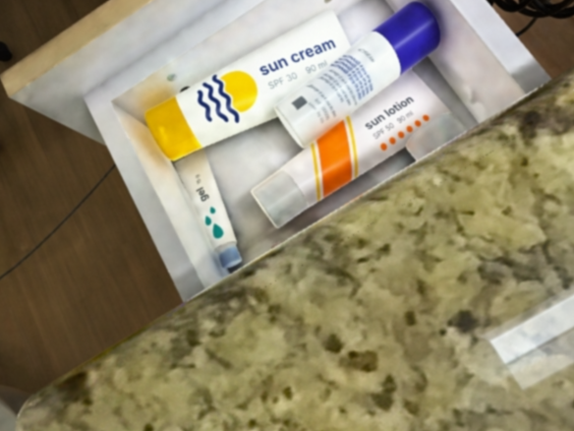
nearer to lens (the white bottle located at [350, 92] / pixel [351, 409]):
pixel [351, 409]
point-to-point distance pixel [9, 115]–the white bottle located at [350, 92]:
54.7 in
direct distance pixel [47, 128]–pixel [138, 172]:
46.6 in
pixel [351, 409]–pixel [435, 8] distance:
9.4 in
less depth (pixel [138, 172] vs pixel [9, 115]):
pixel [138, 172]
